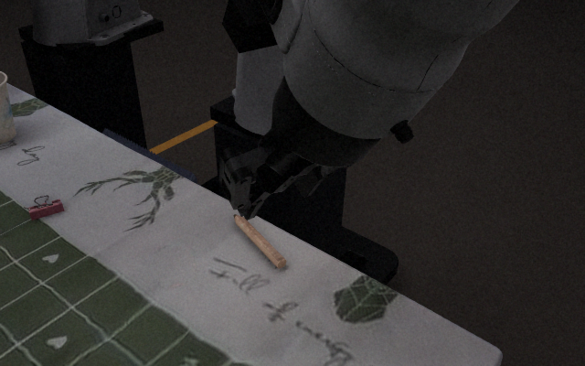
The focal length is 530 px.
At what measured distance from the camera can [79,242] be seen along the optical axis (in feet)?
1.792

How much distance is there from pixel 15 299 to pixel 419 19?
432 mm

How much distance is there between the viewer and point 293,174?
1.238 ft

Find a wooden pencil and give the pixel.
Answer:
(253, 232)

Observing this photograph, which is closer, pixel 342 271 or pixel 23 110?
pixel 342 271

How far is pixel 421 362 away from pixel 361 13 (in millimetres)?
302

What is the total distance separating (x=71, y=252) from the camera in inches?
21.00

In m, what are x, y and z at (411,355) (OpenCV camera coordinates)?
(0.098, 0.141, 0.438)

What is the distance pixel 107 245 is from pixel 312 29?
1.191ft

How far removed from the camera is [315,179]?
1.479 ft

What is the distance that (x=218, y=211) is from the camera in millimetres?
588

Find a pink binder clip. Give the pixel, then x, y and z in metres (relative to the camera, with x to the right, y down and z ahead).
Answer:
(50,210), at (-0.260, 0.030, 0.575)

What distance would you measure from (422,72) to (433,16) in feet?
0.130

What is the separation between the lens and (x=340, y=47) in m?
0.257

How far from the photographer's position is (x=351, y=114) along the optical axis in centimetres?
28.6

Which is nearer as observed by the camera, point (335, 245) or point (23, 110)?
point (23, 110)

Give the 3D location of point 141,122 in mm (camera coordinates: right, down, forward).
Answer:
(-317, -127, 1120)

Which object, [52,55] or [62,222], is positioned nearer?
[62,222]

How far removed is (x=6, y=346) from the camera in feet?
1.438
